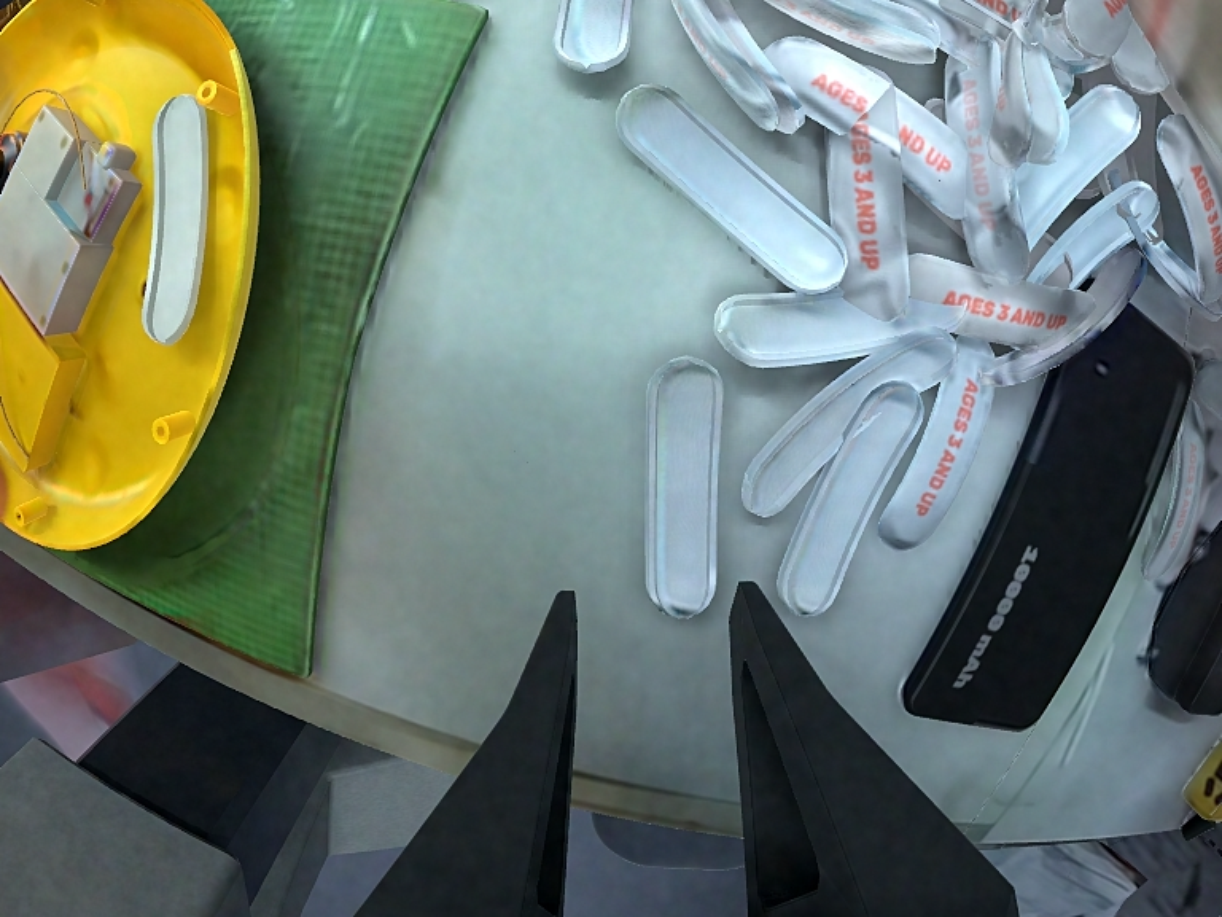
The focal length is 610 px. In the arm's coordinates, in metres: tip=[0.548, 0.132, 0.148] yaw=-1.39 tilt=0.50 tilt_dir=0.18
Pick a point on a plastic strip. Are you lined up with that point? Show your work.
Plastic strip: at (684, 429)
Going straight down, the gripper lands at: (641, 512)
Offset right in the picture: about 0.011 m
Offset up in the picture: about 0.024 m
Picture right, in the arm's axes = (cos(yaw), sin(yaw)) = (cos(-1.39), sin(-1.39)) = (0.180, -0.984)
Picture up, in the arm's axes = (-sin(yaw), cos(yaw)) = (0.984, 0.180)
Move = offset right * picture right + offset up * picture up = 0.011 * (0.180, -0.984) + 0.024 * (0.984, 0.180) = (0.026, -0.007) m
New position = tip + move = (0.548, 0.132) + (0.026, -0.007) = (0.574, 0.125) m
Distance to move = sqrt(0.026^2 + (-0.007)^2) = 0.027 m
Lined up (within 0.02 m)? 0.027 >= 0.02, so no
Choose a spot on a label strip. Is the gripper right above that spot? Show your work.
Label strip: at (785, 94)
Going straight down, the gripper lands at: (641, 512)
Offset right in the picture: about 0.034 m
Offset up in the picture: about 0.112 m
Picture right, in the arm's axes = (cos(yaw), sin(yaw)) = (cos(-1.39), sin(-1.39)) = (0.180, -0.984)
Picture up, in the arm's axes = (-sin(yaw), cos(yaw)) = (0.984, 0.180)
Move = offset right * picture right + offset up * picture up = 0.034 * (0.180, -0.984) + 0.112 * (0.984, 0.180) = (0.116, -0.013) m
New position = tip + move = (0.548, 0.132) + (0.116, -0.013) = (0.664, 0.119) m
Distance to move = sqrt(0.116^2 + (-0.013)^2) = 0.117 m
Lined up (within 0.02 m)? 0.117 >= 0.02, so no
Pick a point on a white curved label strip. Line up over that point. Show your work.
White curved label strip: at (180, 231)
Going straight down, the gripper lands at: (641, 512)
Offset right in the picture: about -0.132 m
Offset up in the picture: about 0.087 m
Picture right, in the arm's axes = (cos(yaw), sin(yaw)) = (cos(-1.39), sin(-1.39)) = (0.180, -0.984)
Picture up, in the arm's axes = (-sin(yaw), cos(yaw)) = (0.984, 0.180)
Move = offset right * picture right + offset up * picture up = -0.132 * (0.180, -0.984) + 0.087 * (0.984, 0.180) = (0.062, 0.146) m
New position = tip + move = (0.548, 0.132) + (0.062, 0.146) = (0.610, 0.278) m
Distance to move = sqrt(0.062^2 + 0.146^2) = 0.159 m
Lined up already (within 0.02 m)? 0.159 >= 0.02, so no
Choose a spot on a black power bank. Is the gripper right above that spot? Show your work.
Black power bank: at (1036, 532)
Going straight down, the gripper lands at: (641, 512)
Offset right in the picture: about 0.132 m
Offset up in the picture: about -0.007 m
Picture right, in the arm's axes = (cos(yaw), sin(yaw)) = (cos(-1.39), sin(-1.39)) = (0.180, -0.984)
Picture up, in the arm's axes = (-sin(yaw), cos(yaw)) = (0.984, 0.180)
Move = offset right * picture right + offset up * picture up = 0.132 * (0.180, -0.984) + (-0.007) * (0.984, 0.180) = (0.017, -0.131) m
New position = tip + move = (0.548, 0.132) + (0.017, -0.131) = (0.565, 0.001) m
Distance to move = sqrt(0.017^2 + (-0.131)^2) = 0.132 m
Lined up (within 0.02 m)? 0.132 >= 0.02, so no
